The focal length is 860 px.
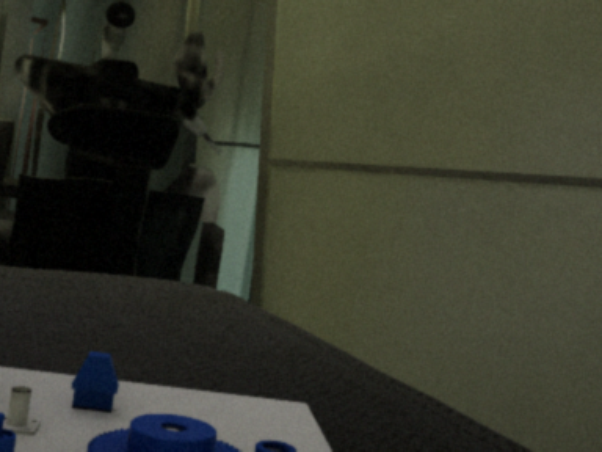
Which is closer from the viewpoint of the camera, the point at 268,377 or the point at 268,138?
the point at 268,377

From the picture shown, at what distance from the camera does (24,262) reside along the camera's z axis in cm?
201.3

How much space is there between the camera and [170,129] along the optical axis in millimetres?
2038

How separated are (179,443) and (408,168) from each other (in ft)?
3.464

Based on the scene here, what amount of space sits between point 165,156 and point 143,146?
5.7 cm

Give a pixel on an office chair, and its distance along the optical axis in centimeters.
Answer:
(145,220), 209.3 centimeters

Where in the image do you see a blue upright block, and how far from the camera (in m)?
(93, 375), 0.402 m

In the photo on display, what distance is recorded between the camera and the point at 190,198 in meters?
2.124

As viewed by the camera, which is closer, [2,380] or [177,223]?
[2,380]

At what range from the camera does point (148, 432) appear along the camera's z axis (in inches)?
12.52

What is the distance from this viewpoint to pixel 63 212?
2.029m

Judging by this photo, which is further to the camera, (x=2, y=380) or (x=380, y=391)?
(x=380, y=391)

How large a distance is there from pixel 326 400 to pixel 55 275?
0.436 meters

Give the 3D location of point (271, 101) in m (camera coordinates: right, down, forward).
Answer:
(-0.050, -0.217, 1.496)

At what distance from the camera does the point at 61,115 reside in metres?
2.002

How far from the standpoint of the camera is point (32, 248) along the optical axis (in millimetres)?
2015

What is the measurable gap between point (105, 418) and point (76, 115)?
1.700m

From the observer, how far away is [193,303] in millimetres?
824

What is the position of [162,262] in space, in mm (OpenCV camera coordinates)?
(-343, 91, 2117)
